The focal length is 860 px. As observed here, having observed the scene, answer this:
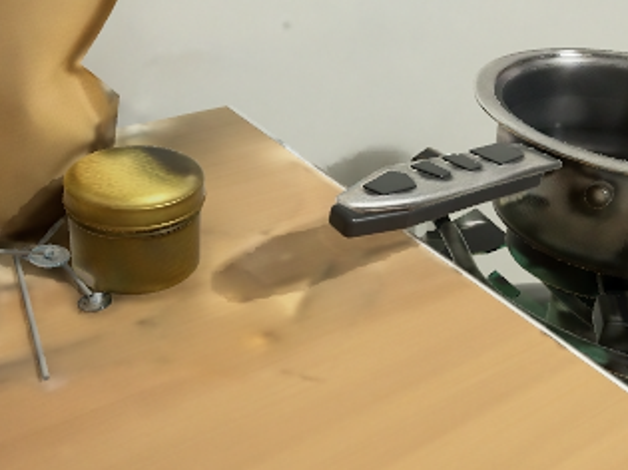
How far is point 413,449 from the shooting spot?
1.145ft

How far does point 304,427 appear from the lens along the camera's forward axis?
13.97 inches

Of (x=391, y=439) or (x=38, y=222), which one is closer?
(x=391, y=439)

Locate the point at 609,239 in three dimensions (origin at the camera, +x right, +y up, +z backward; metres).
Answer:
(0.177, -0.003, -0.512)

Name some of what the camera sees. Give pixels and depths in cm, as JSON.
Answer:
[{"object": "small gold candle tin", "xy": [156, 255], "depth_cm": 41.1}, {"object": "candle wicks", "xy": [58, 257], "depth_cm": 43.4}, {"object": "pot", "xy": [609, 190], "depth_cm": 47.6}]

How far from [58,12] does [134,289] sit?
0.14m

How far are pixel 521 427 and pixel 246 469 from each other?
117 millimetres

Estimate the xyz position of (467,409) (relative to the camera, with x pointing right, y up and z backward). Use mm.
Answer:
(66, -75, -371)

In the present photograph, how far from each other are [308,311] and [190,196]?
8.0 cm

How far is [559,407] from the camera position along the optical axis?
0.38 meters

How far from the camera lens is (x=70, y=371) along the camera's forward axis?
0.37 m

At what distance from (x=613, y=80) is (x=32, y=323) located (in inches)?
17.73

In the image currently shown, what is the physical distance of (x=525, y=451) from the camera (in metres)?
0.35

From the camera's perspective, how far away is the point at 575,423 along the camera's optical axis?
368 mm

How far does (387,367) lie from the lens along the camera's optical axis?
0.39 m

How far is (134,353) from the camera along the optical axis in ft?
1.26

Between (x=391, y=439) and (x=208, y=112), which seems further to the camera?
(x=208, y=112)

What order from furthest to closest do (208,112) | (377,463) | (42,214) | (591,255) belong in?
1. (208,112)
2. (591,255)
3. (42,214)
4. (377,463)
